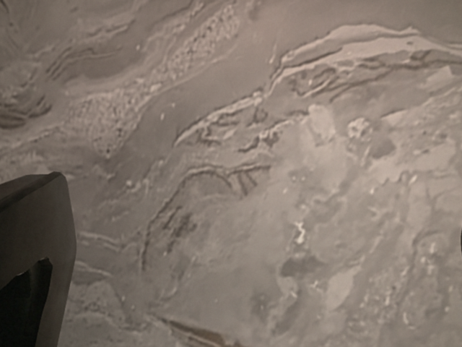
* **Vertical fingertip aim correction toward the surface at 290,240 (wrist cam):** down
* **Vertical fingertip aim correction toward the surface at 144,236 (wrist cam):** down
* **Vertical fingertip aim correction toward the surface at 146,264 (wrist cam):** down
